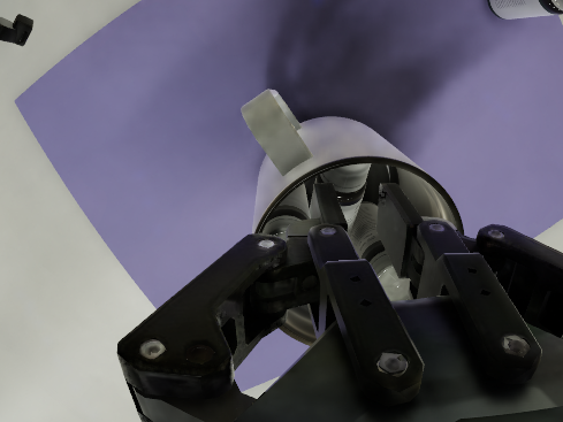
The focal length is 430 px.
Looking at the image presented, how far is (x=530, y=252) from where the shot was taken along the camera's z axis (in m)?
0.11

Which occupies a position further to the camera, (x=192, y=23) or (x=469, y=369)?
(x=192, y=23)

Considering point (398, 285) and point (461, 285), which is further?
point (398, 285)

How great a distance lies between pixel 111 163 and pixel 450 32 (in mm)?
216

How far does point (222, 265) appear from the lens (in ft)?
0.36

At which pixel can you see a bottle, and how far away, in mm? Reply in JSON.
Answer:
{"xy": [529, 1], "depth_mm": 168}

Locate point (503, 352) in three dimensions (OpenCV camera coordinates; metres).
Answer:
(0.042, 0.028, 0.071)

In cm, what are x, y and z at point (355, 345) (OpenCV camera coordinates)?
(1.4, 2.5, 7.7)

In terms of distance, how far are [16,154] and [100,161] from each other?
0.07m

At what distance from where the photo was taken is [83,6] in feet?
0.69

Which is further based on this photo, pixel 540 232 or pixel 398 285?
pixel 540 232

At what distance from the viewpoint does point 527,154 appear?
24.6cm

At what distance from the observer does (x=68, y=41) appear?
218mm

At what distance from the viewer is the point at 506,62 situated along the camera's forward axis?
22.4cm

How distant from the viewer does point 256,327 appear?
0.393ft

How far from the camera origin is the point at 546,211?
0.855ft

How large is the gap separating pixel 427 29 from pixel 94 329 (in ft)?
0.99

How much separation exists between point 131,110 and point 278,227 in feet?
0.41
